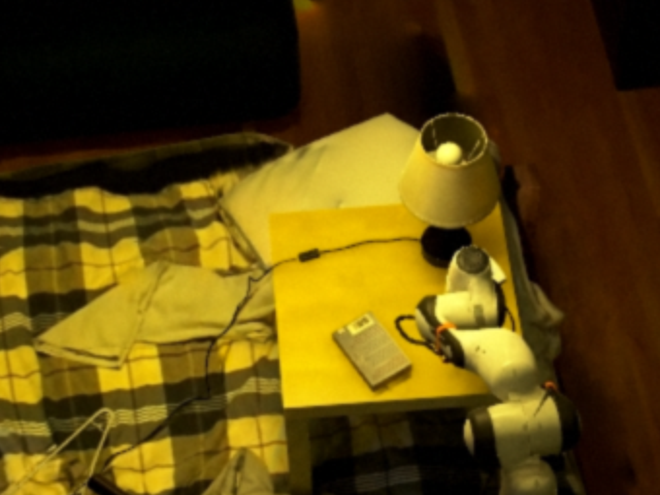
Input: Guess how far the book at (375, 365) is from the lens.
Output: 4.31m
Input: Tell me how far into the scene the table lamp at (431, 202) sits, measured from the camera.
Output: 4.24m
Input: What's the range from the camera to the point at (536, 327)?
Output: 4.95m
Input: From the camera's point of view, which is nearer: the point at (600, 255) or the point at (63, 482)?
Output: the point at (63, 482)
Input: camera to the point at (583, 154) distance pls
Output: 6.10m
